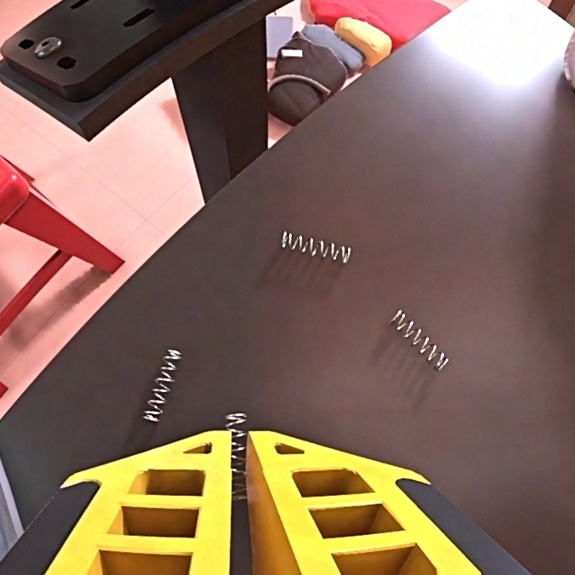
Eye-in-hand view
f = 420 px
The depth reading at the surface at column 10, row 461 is 9.3 cm.
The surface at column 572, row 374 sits 11.3 cm from the camera.
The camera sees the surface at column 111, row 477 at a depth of 5.4 cm.
